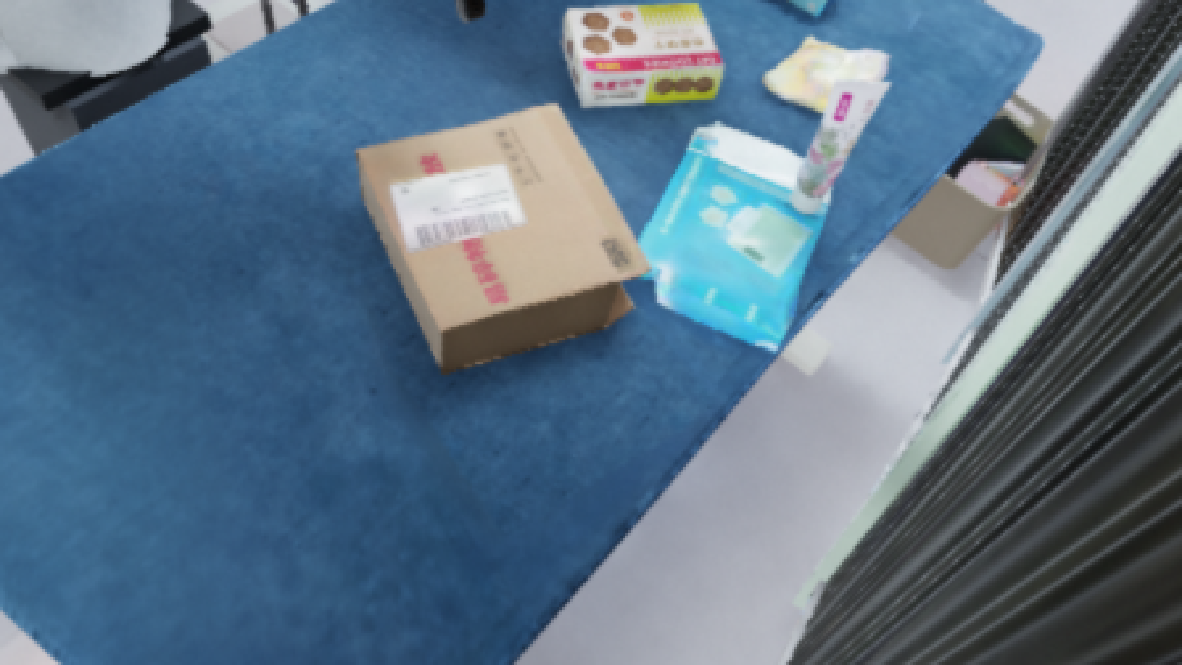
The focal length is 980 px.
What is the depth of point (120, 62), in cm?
89.7
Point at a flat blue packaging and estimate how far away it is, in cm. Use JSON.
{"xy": [729, 230], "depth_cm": 96.7}
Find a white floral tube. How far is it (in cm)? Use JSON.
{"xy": [845, 114], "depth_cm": 89.2}
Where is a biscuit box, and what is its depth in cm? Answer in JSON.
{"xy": [668, 48], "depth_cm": 103.1}
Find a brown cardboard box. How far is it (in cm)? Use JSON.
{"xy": [521, 230], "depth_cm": 82.3}
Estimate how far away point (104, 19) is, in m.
0.867
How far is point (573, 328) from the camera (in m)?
0.850
